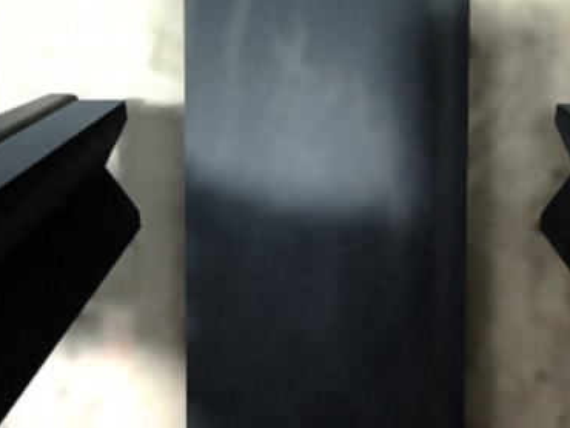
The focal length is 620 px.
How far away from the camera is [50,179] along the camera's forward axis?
0.243 feet

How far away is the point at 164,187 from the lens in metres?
0.122

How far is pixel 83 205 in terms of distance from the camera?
9.2 centimetres

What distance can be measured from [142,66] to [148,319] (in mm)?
49

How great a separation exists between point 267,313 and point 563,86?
70 mm

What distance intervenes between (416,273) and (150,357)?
56 mm

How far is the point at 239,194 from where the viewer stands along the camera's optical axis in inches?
4.20

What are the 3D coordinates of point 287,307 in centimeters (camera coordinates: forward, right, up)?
(10.7, 0.1, -1.6)

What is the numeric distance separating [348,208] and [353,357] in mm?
26

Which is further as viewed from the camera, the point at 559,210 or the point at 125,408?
the point at 125,408

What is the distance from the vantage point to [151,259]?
0.406ft

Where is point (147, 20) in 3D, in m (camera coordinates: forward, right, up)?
(0.121, -0.026, 0.037)

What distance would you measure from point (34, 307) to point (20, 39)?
7.1 cm

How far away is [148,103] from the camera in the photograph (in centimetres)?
12.2

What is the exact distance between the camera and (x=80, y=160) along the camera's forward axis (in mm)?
84

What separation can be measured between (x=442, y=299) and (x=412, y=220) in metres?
0.015

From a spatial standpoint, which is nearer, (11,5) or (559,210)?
(559,210)

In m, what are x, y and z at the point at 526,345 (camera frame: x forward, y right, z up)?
(0.118, 0.047, -0.026)

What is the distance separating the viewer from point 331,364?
10.7 centimetres

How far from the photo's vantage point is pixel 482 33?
0.114 metres
